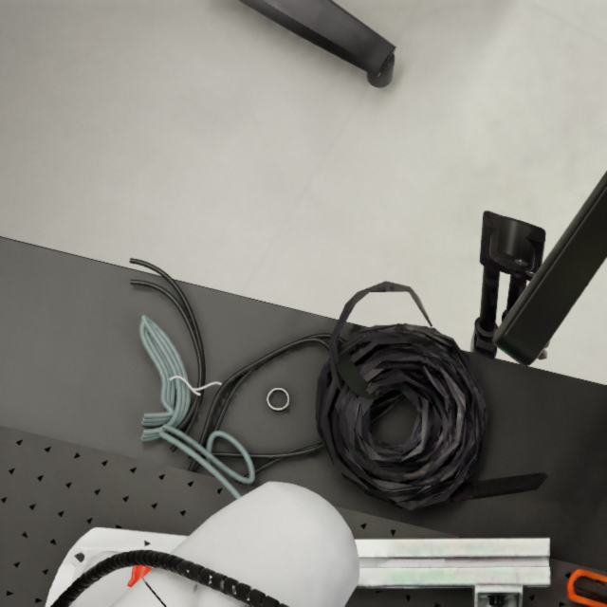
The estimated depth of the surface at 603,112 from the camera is 2.8 metres.
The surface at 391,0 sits 2.9 metres from the camera.
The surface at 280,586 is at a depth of 1.5 metres.
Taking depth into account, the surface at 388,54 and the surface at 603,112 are 0.3 metres apart.
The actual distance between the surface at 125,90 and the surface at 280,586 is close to 1.4 metres.
